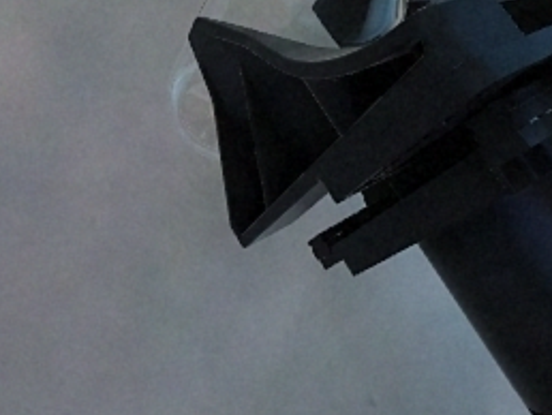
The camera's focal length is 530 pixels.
The distance between the lens and the point at (33, 405) is 0.192 meters.
Straight-line distance, the point at (236, 37) to the point at (191, 167): 0.095 meters.
The range from the camera to the point at (236, 37) is 0.155 meters.
Of the pair the point at (428, 114) and the point at (471, 232), the one farther out is the point at (471, 232).
Checking the point at (332, 358) against the point at (347, 88), the farther from the camera turns out to be the point at (332, 358).
